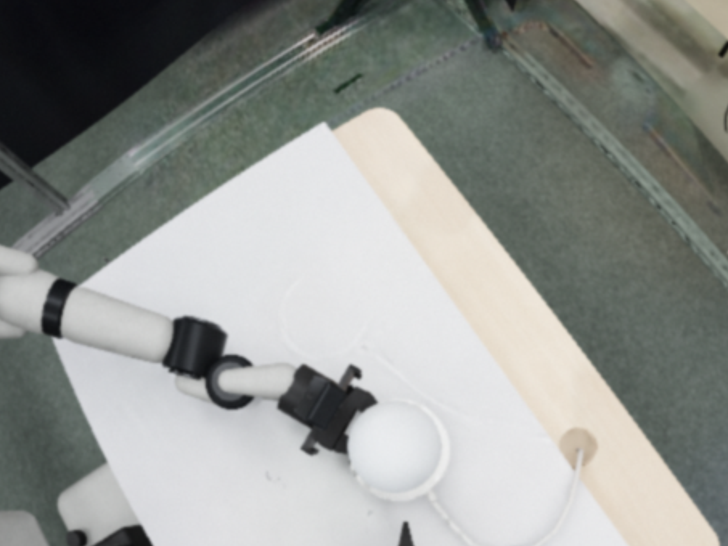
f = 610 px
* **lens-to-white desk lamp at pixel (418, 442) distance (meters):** 0.51
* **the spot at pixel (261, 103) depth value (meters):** 1.62
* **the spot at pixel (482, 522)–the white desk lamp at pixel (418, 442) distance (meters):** 0.23
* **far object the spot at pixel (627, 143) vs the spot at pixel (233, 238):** spot at pixel (627, 143)
